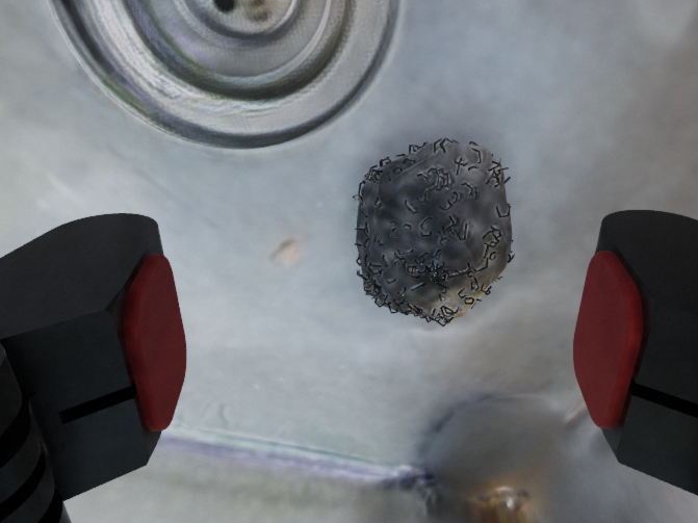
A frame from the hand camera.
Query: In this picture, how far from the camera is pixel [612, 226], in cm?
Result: 12.3
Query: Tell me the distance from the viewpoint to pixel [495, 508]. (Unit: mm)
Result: 369
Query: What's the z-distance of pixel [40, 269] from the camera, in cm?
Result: 11.0
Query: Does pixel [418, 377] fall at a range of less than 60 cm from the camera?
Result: yes
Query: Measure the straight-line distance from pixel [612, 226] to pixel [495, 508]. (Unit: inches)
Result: 12.1
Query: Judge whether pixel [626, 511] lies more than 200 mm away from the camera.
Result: yes
